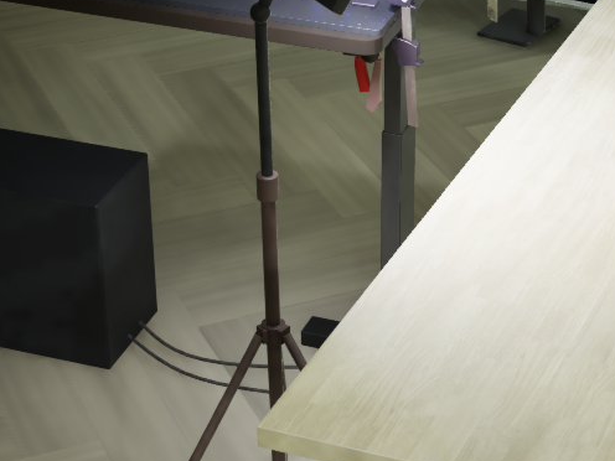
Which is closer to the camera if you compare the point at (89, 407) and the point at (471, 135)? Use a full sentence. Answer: From the camera's viewpoint, the closer of the point at (89, 407) and the point at (471, 135) is the point at (89, 407).
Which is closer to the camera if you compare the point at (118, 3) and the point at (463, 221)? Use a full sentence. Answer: From the camera's viewpoint, the closer of the point at (118, 3) and the point at (463, 221) is the point at (463, 221).
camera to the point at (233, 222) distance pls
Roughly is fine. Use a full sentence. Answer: The distance from the camera to the point at (233, 222) comes out to 13 ft.
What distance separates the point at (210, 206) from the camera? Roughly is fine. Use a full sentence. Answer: The image puts the point at (210, 206) at a depth of 14 ft.
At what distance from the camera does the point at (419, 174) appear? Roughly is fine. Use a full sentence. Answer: Seen from the camera, the point at (419, 174) lies at a depth of 14 ft.
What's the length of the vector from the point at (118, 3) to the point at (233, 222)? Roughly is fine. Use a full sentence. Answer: The straight-line distance between the point at (118, 3) and the point at (233, 222) is 3 ft.
